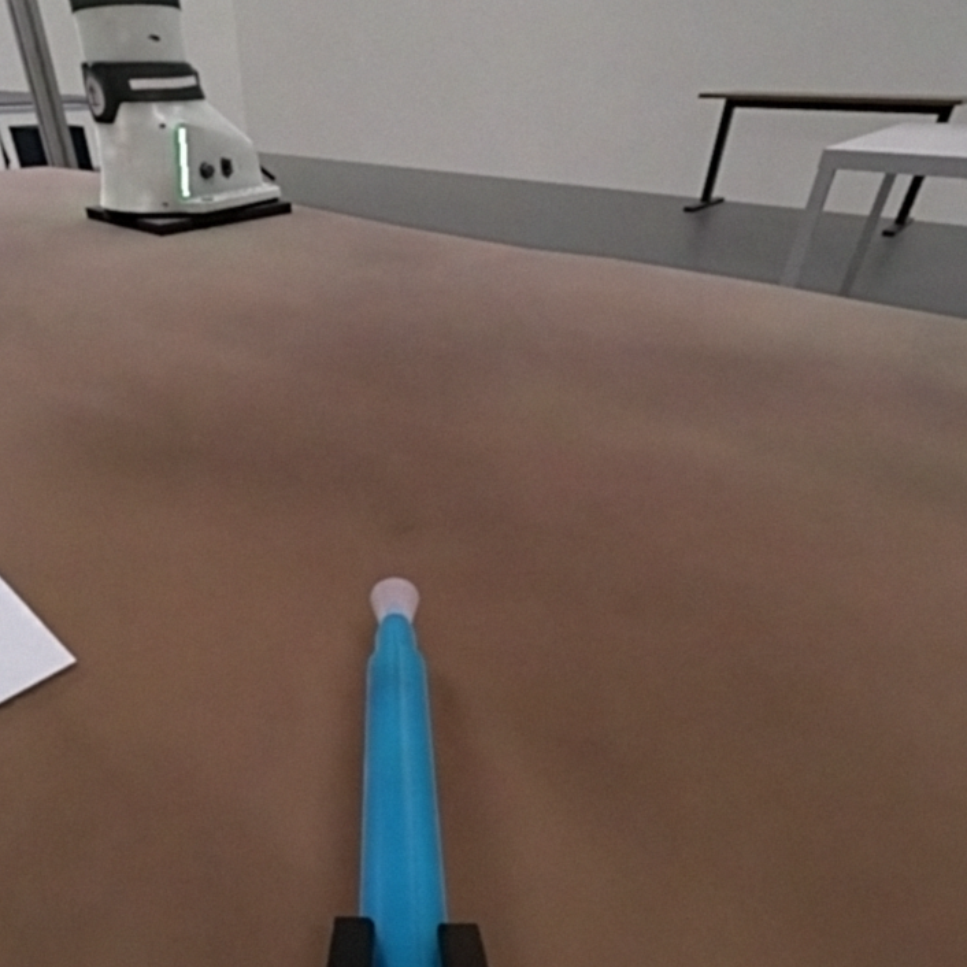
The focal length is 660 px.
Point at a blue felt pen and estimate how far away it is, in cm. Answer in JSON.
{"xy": [395, 901], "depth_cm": 10.9}
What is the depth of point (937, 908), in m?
0.153
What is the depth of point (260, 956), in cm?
14.5
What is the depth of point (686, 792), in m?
0.178
